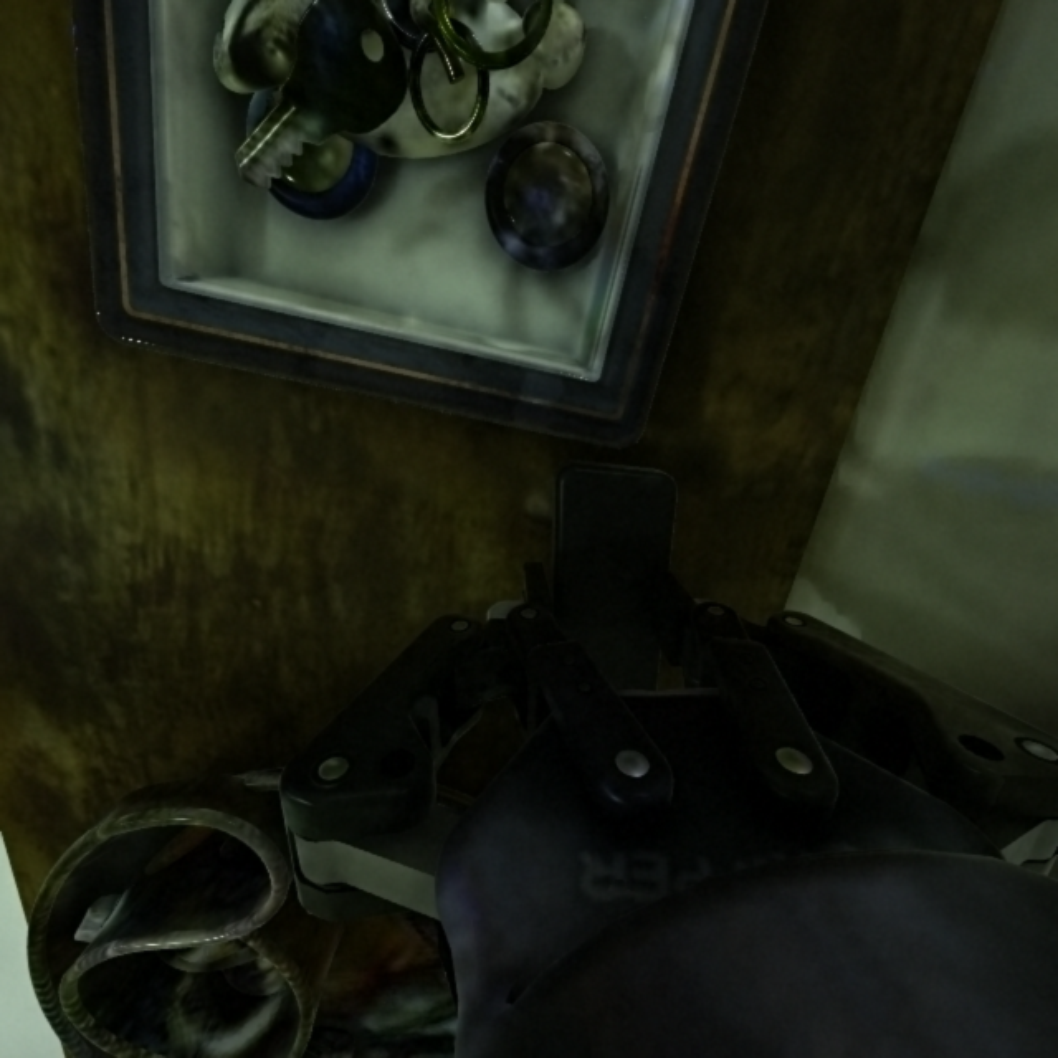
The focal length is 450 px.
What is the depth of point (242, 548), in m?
0.177
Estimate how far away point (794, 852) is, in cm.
6.2
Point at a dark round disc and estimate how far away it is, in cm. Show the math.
Pixel: (548, 169)
Edges: (484, 195), (610, 195)
Span in pixels = 610 - 484 = 126 px
Actual span ~ 3.7 cm
Depth = focal length * actual span / span in pixels = 450 * 3.7 / 126 = 13.2 cm
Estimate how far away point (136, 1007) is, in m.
0.210
